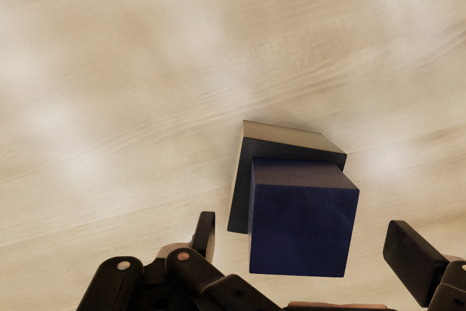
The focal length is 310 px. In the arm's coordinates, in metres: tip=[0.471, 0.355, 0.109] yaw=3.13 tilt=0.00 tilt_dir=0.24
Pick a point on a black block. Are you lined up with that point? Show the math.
Black block: pixel (251, 137)
Where the gripper would land: (288, 195)
Error right in the image ≈ -0.026 m
Error up in the image ≈ 0.037 m
Image right, in the arm's axes = (cos(yaw), sin(yaw)) = (cos(3.13), sin(3.13)) = (-1.000, 0.012)
Image up, in the arm's axes = (-sin(yaw), cos(yaw)) = (-0.012, -1.000)
Move = error right × image right + error up × image up = -0.026 × (-1.000, 0.012) + 0.037 × (-0.012, -1.000) = (0.026, -0.037) m
Target = tip + move = (0.471, 0.355) + (0.026, -0.037) = (0.497, 0.318) m
Distance to move = √(0.026² + (-0.037)²) = 0.045 m
Lined up (within 0.02 m)? 0.045 ≥ 0.02, so no
